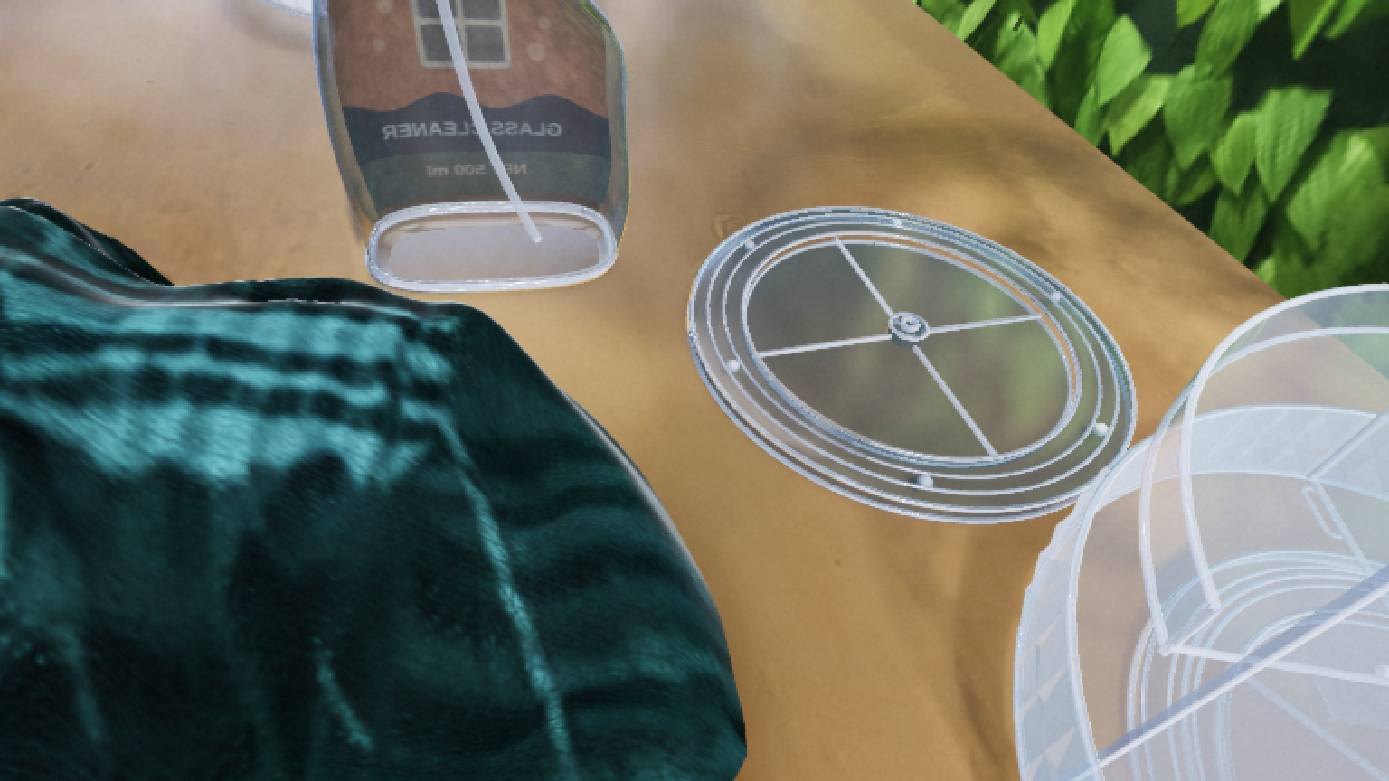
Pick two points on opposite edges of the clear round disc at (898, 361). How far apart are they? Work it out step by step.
Real span ≈ 16.0 cm
Edge pixels: (691, 292), (1132, 439)
Span in the image = √((1132 - 691)² + (439 - 292)²) = 465 px
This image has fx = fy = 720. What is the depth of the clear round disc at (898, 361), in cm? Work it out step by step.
Distance from the camera = focal length · real span / span in the image = 720 · 16.0 / 465 = 24.8 cm
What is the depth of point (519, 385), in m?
0.179
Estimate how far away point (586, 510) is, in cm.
16.4
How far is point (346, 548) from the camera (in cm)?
14.7
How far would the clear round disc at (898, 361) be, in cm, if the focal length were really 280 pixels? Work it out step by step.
Distance from the camera = focal length · real span / span in the image = 280 · 16.0 / 465 = 9.6 cm
